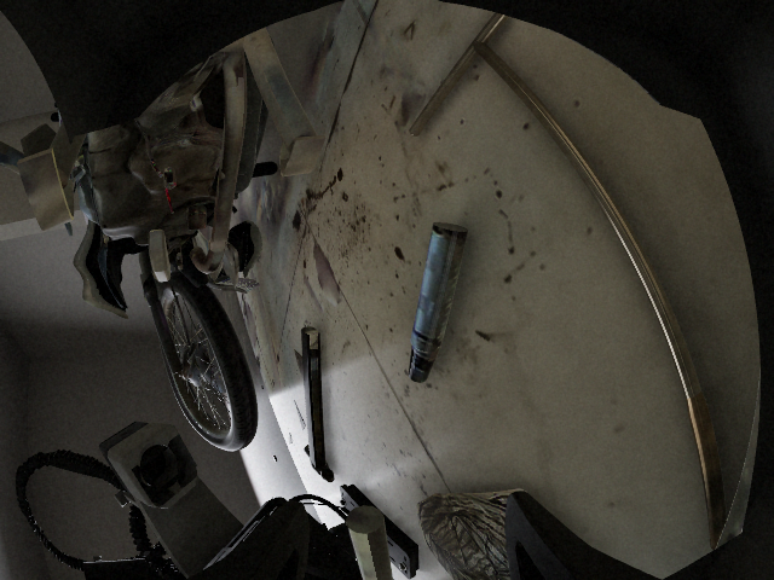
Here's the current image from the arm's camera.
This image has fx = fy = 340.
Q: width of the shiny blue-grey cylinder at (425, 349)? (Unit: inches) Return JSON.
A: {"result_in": 1.0}
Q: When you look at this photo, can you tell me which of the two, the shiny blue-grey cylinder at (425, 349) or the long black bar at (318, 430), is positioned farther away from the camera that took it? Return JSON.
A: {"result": "long black bar"}
